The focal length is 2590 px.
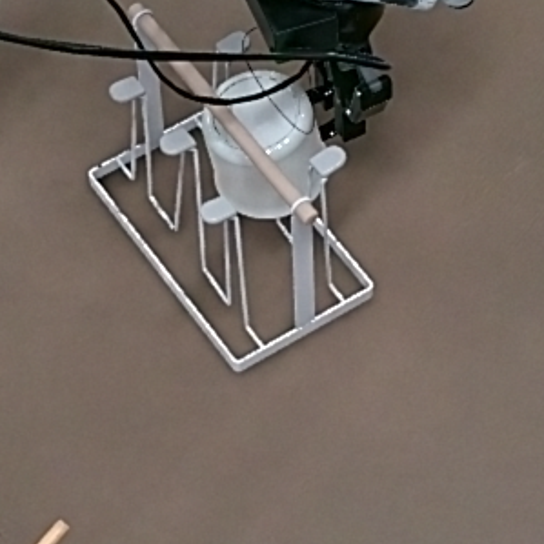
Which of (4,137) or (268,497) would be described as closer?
(268,497)

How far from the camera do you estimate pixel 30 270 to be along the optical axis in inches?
81.92

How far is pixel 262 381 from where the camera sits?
6.618 feet

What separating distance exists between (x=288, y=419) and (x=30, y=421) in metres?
0.200

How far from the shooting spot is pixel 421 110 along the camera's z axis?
2166 mm

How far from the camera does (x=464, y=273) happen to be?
6.794 feet

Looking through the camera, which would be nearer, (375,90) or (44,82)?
(375,90)

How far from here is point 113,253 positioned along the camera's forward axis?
2.088 metres

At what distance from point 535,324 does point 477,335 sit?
47 millimetres

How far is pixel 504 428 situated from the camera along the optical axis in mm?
1989

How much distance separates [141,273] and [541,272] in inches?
12.61

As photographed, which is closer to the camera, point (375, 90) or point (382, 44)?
point (375, 90)

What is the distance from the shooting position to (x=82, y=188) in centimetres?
212.6

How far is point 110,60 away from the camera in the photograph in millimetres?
2202

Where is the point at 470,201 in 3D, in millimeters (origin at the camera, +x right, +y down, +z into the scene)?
(162, -58, 2111)

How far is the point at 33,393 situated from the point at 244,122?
26.9 centimetres

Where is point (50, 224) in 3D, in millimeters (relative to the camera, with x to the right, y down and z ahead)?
(-181, -39, 2106)
